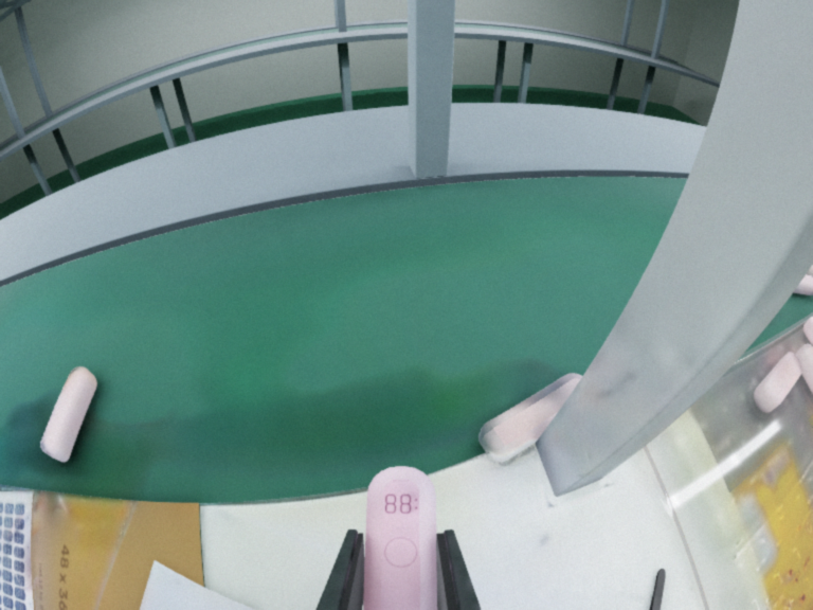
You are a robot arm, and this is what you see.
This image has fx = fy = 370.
the pink block at <61, 437> depth along approach from fingertips:
8.5 centimetres
the brown cardboard mat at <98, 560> separation from fingertips:
24.3 centimetres
the pink block at <61, 437> left/right from fingers:
30.6 centimetres left
